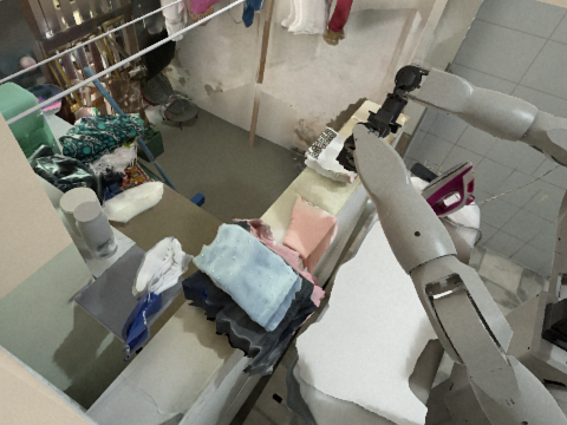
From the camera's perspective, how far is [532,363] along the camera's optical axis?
850 millimetres

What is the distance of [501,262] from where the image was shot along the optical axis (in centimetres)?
258.0

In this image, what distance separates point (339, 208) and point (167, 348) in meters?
0.571

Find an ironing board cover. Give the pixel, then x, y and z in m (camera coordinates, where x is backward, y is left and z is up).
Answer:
[319,409], at (-1.016, -0.092, -0.527)

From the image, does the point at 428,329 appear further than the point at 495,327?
Yes

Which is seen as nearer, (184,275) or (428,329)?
(428,329)

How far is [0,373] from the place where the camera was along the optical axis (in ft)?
0.859

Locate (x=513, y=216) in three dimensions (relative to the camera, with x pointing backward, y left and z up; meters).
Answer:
(-2.392, -1.396, -0.021)

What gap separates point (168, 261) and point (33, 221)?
24.1 centimetres

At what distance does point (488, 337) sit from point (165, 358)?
0.571m

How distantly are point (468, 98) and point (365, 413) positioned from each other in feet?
2.879

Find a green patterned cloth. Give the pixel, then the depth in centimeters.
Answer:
(90, 145), 142.1 centimeters

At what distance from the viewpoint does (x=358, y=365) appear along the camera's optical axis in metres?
1.098

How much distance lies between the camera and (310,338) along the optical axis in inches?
44.40

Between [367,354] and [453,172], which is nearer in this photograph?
[367,354]

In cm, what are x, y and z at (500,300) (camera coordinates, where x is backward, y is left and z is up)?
(-239.6, -131.2, -53.4)

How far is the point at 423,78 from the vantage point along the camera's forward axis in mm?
2023

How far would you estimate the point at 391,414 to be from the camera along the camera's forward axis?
1.030 m

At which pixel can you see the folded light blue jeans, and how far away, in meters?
[228,268], 0.676 meters

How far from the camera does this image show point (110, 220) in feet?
4.544
